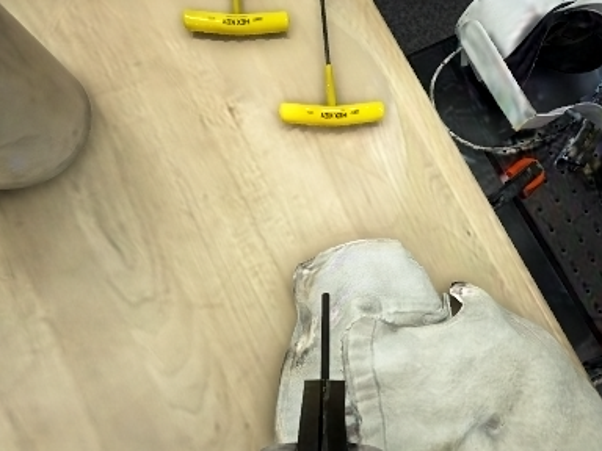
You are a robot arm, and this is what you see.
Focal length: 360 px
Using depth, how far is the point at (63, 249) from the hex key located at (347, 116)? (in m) It's about 0.220 m.
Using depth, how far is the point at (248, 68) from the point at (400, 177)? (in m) It's about 0.147 m.
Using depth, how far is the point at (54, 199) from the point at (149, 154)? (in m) It's about 0.070 m.
